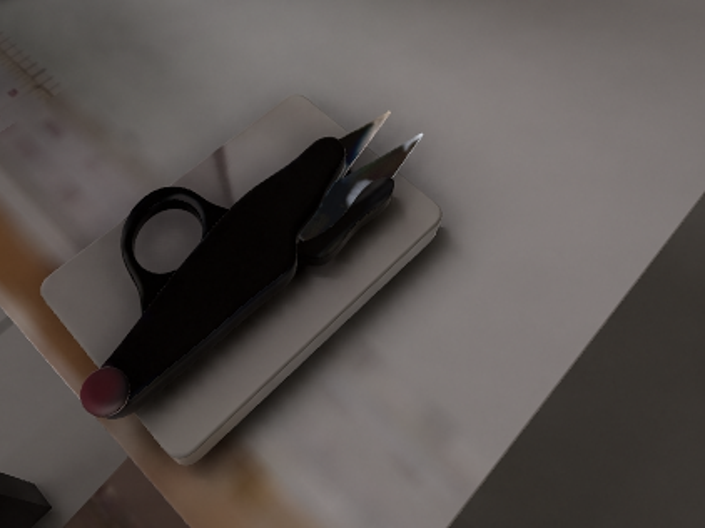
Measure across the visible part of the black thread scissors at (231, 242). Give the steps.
Real size ~ 4.3 cm
Edges: (189, 188), (272, 295)
Size in pixels = sqrt((272 - 189)**2 + (295 - 188)**2) = 135 px
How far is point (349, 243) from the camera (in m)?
0.20
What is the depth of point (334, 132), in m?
0.22
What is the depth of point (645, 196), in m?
0.22
